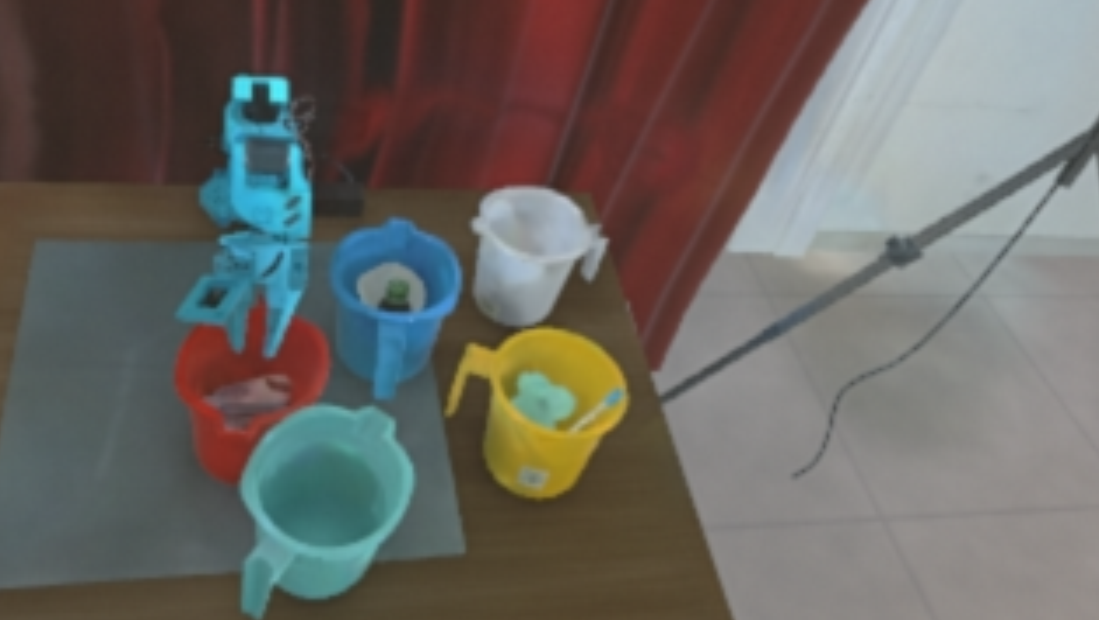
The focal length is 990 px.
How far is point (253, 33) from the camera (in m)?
1.36
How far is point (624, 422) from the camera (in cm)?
102.1
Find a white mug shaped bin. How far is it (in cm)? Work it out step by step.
Position in the image: (523, 292)
Edge pixels: (476, 301), (573, 203)
Size in the image = sqrt((573 - 476)**2 + (301 - 203)**2) = 138 px
True size ~ 15.1 cm
Distance from the camera = focal length * true size / size in the image = 990 * 15.1 / 138 = 108.3 cm
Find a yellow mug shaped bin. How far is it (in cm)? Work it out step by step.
Position in the image: (512, 436)
Edge pixels: (466, 354), (594, 447)
Size in the image = sqrt((594 - 466)**2 + (447 - 354)**2) = 158 px
True size ~ 14.0 cm
Distance from the camera = focal length * true size / size in the image = 990 * 14.0 / 158 = 87.7 cm
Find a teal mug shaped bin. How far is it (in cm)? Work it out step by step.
Position in the image: (327, 471)
Edge pixels: (327, 406), (327, 594)
Size in the image = 594 - 406 = 188 px
True size ~ 14.8 cm
Distance from the camera = focal length * true size / size in the image = 990 * 14.8 / 188 = 77.9 cm
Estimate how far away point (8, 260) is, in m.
1.03
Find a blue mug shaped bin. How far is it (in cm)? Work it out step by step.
Position in the image: (414, 334)
Edge pixels: (350, 367), (418, 231)
Size in the image = sqrt((418 - 350)**2 + (367 - 231)**2) = 152 px
True size ~ 15.1 cm
Distance from the camera = focal length * true size / size in the image = 990 * 15.1 / 152 = 98.3 cm
